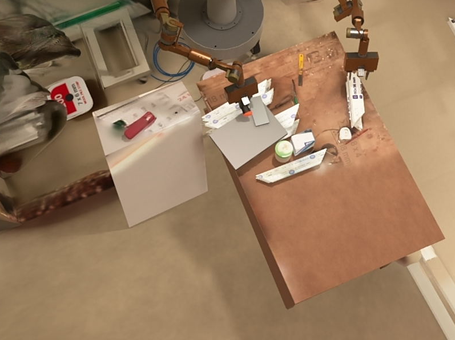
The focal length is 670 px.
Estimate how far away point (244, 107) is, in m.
3.236
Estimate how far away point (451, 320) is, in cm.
379.7
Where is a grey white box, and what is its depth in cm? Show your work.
Location: (180, 171)
Endpoints: (109, 168), (203, 137)
Apparent size = sqrt((203 - 109)^2 + (168 - 137)^2) = 99 px
True size: about 50.7 cm
Distance from the camera = focal length * true size / apparent size = 670 * 50.7 / 99 = 343.1 cm
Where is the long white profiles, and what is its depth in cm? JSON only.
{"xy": [454, 294], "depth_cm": 385.6}
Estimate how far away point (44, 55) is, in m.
4.206
